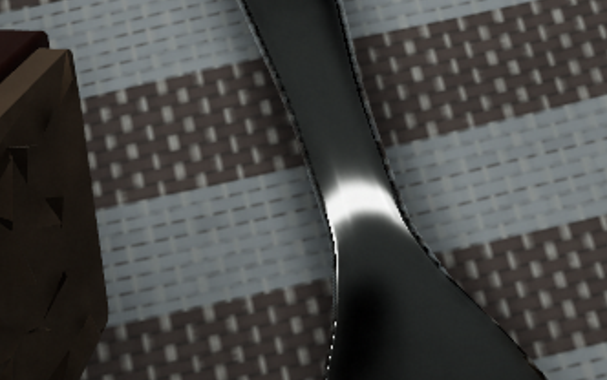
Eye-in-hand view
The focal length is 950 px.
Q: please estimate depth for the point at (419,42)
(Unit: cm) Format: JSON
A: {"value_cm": 9.2}
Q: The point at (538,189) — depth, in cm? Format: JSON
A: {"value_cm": 8.7}
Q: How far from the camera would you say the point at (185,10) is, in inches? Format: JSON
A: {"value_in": 3.7}
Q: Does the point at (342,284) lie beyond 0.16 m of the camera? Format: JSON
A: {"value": false}
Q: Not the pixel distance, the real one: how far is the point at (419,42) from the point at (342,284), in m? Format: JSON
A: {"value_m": 0.027}
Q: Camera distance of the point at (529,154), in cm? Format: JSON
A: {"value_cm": 8.8}
